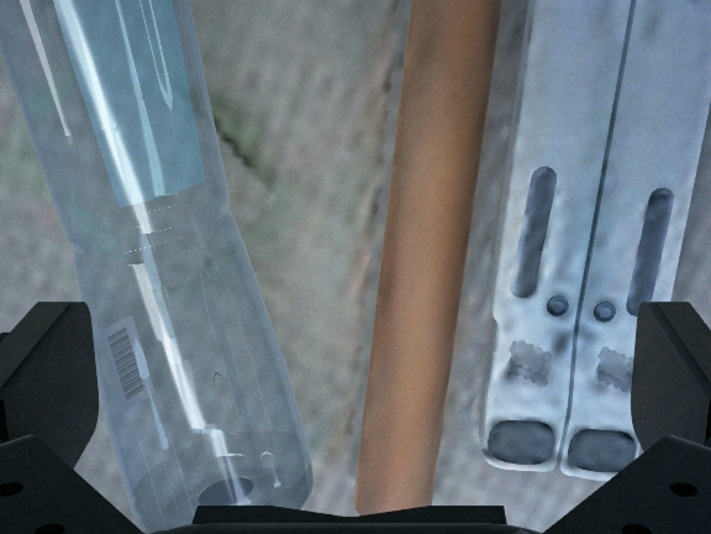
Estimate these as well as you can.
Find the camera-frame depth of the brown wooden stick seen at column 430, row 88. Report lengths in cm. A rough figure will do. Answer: 32
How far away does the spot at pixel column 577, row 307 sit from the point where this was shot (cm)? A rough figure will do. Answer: 36
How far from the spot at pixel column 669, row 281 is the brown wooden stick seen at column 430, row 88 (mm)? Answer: 107
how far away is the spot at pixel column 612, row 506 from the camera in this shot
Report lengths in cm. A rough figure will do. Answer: 9
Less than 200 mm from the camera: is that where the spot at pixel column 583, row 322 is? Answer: No.
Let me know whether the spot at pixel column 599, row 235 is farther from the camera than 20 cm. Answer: Yes.
